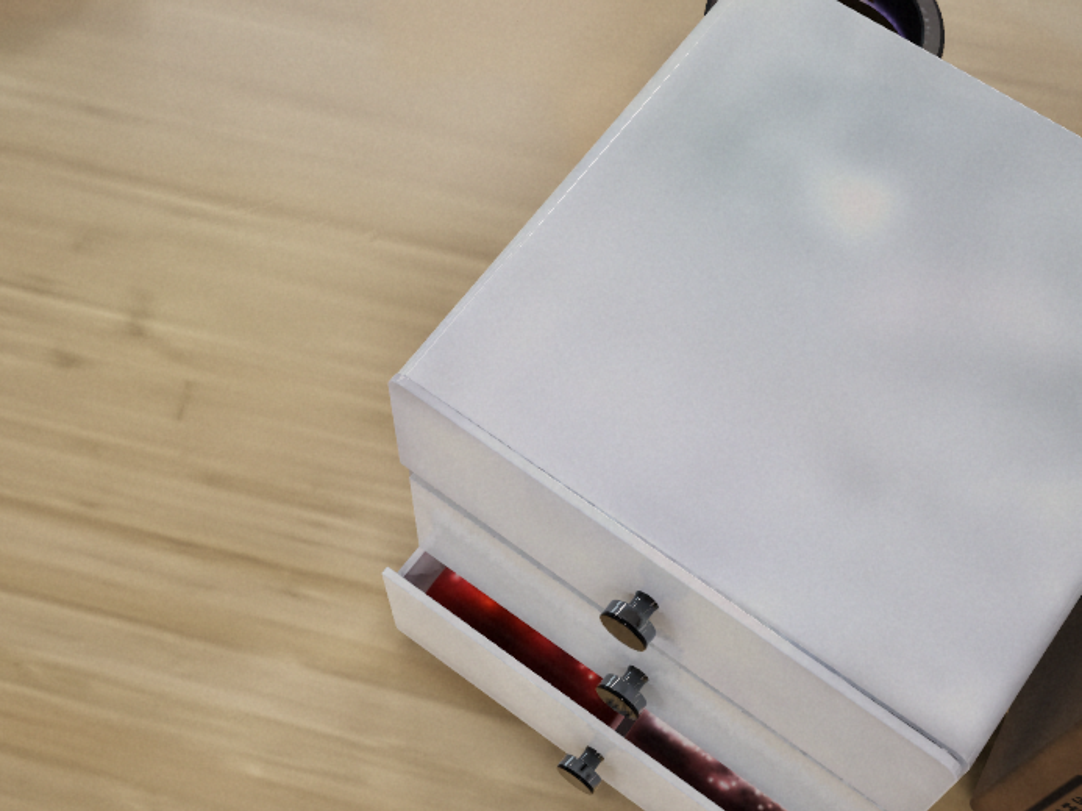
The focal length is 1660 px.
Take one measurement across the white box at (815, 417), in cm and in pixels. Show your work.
Real span ≈ 22.5 cm
Opposite edges: (541, 734), (1065, 128)
Apparent span = √((1065 - 541)² + (734 - 128)²) = 801 px
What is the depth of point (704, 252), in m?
0.419
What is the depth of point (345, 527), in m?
0.566
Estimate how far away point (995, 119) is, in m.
0.433
